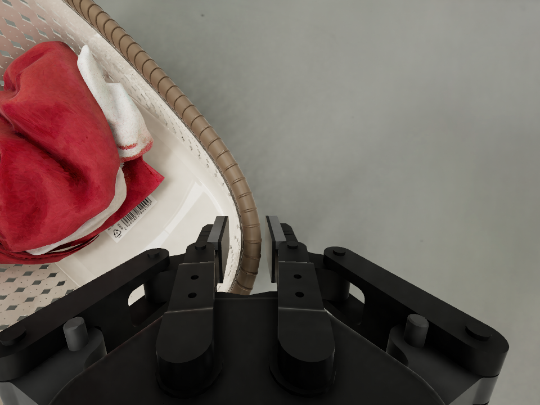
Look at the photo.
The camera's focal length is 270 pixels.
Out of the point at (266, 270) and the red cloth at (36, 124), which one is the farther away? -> The point at (266, 270)
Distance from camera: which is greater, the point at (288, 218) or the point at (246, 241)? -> The point at (288, 218)
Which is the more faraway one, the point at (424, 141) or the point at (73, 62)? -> The point at (424, 141)
